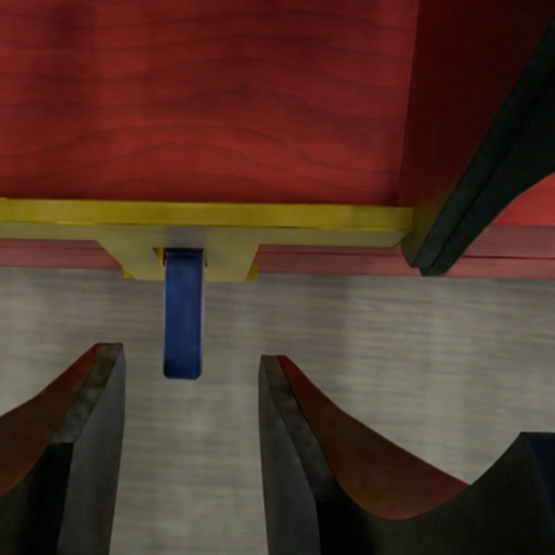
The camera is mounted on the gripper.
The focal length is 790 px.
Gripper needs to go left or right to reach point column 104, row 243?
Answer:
left
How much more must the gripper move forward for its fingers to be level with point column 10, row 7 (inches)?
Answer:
approximately 1.7 in
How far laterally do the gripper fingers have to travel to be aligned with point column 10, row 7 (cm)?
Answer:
left 3.2 cm
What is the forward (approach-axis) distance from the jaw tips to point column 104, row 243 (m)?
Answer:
approximately 0.008 m
